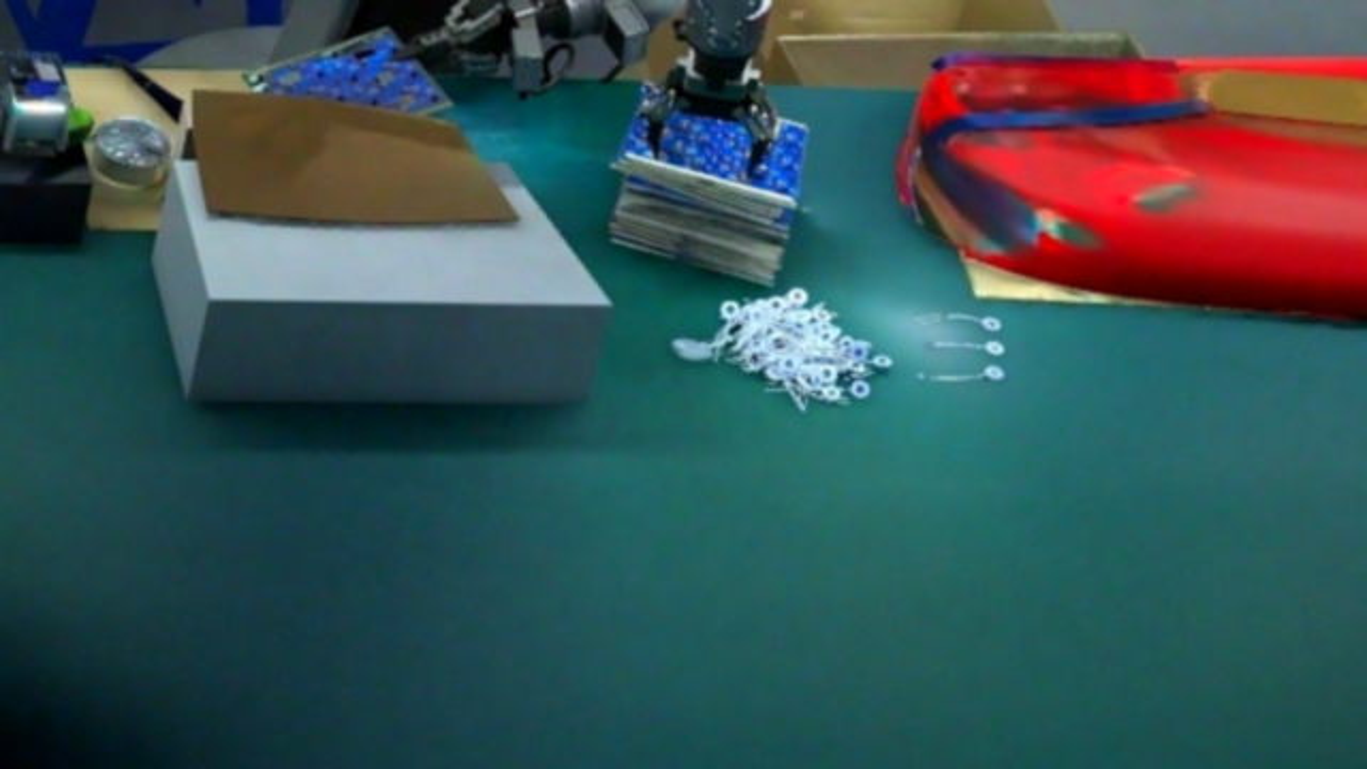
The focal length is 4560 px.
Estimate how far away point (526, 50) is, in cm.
448.2
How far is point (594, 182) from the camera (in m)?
4.520
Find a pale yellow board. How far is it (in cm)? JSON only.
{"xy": [1004, 287], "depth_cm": 454.2}
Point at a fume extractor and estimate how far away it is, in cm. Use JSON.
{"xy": [325, 225], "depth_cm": 417.3}
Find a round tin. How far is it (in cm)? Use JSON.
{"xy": [122, 152], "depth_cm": 430.4}
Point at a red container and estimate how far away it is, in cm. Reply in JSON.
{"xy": [1086, 186], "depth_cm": 455.6}
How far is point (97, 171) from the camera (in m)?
4.307
